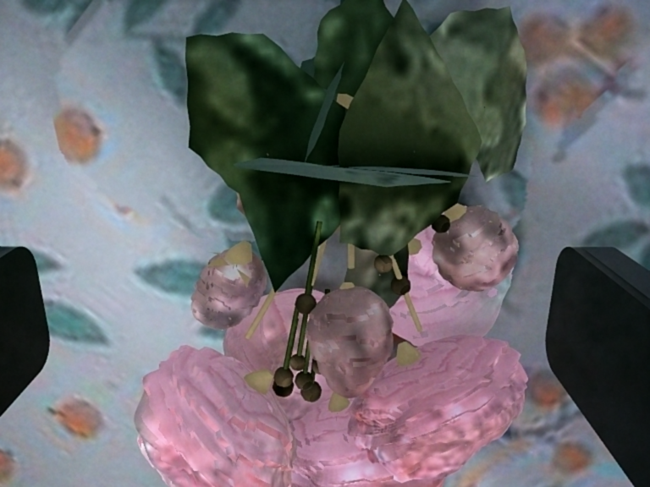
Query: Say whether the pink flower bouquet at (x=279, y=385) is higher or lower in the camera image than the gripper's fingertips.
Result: lower
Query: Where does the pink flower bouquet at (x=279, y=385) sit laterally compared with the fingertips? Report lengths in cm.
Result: left: 1.0 centimeters
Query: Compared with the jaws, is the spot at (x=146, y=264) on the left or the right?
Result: left
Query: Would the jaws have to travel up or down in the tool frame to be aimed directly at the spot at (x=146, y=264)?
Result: down
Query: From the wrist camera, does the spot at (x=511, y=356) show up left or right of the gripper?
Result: right
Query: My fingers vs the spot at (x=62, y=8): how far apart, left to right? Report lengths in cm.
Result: left: 10.6 centimeters
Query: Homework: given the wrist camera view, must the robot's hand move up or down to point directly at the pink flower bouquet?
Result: down
